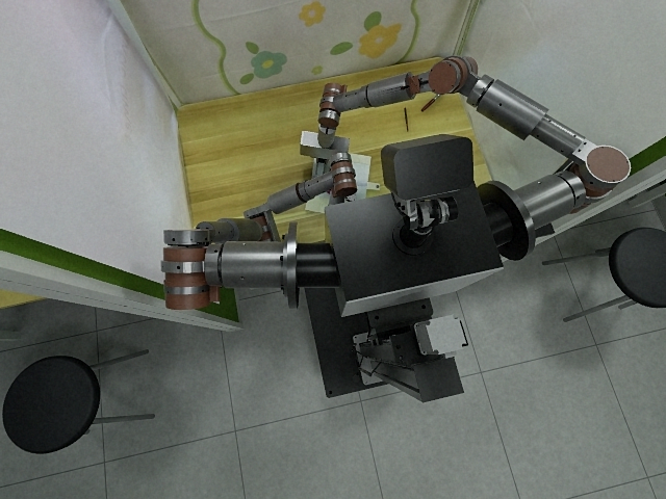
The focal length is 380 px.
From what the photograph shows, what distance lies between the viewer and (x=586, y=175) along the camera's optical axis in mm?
748

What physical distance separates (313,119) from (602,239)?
1.695 meters

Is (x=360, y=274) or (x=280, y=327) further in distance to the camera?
(x=280, y=327)

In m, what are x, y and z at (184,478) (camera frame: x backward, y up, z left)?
(-1.703, -1.035, 0.669)

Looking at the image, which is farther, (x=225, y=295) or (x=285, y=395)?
(x=285, y=395)

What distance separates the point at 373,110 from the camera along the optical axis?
135.4 cm

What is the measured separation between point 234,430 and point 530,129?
5.586 ft

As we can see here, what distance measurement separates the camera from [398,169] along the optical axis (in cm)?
49.7

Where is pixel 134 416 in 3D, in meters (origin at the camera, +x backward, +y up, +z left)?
(-1.636, -0.724, 0.859)

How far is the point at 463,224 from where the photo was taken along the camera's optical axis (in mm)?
682

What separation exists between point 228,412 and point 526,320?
1523mm

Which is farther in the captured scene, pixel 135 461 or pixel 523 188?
pixel 135 461

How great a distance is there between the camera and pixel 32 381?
136.1cm

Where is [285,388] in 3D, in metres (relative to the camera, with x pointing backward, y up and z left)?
(-1.806, -0.664, 0.226)

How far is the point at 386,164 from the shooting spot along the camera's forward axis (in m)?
0.533

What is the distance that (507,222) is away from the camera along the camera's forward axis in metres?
0.743

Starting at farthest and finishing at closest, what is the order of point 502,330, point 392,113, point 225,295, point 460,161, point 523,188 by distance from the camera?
point 502,330, point 225,295, point 392,113, point 523,188, point 460,161

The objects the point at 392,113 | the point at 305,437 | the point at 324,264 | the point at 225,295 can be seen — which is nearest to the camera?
the point at 324,264

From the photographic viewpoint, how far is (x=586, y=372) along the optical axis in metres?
1.835

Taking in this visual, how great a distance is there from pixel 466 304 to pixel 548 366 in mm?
482

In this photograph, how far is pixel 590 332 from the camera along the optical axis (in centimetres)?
188.6

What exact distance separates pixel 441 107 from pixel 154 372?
5.683 ft

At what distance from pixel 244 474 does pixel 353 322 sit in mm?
893
